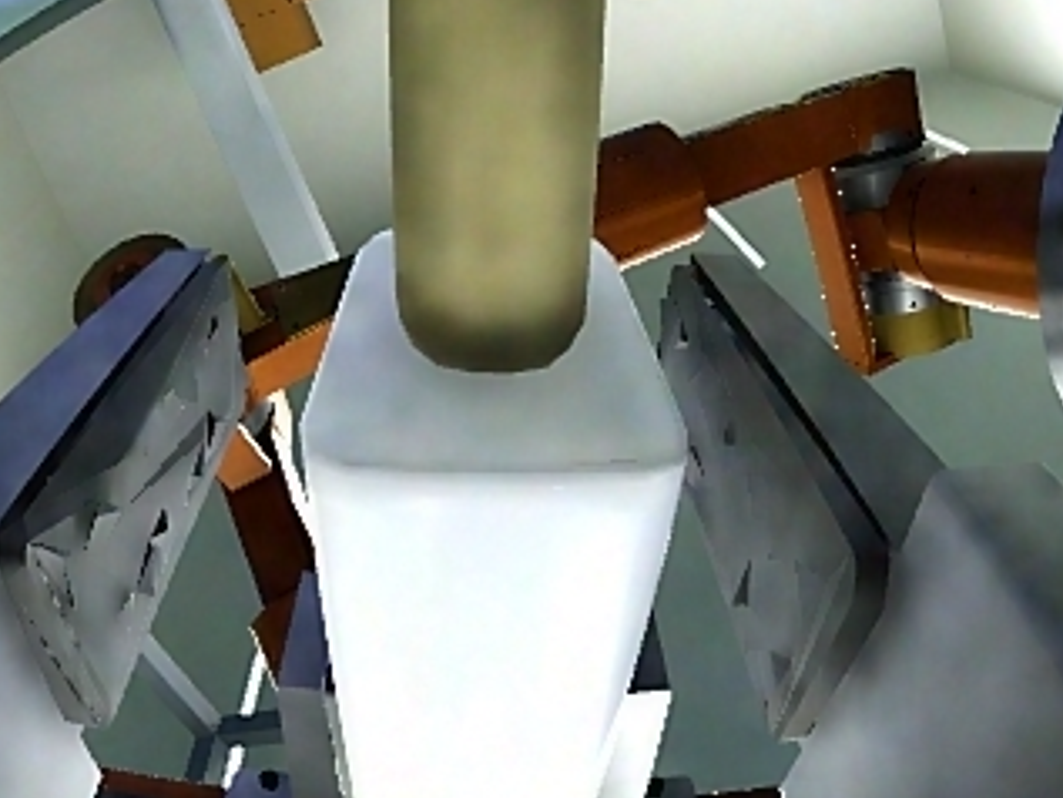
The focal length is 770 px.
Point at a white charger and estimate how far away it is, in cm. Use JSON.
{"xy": [497, 568], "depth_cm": 4.5}
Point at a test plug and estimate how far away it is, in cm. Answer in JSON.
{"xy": [484, 65], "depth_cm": 4.0}
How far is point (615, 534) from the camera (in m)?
0.04
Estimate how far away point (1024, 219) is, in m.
0.26
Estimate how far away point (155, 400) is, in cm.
4.8
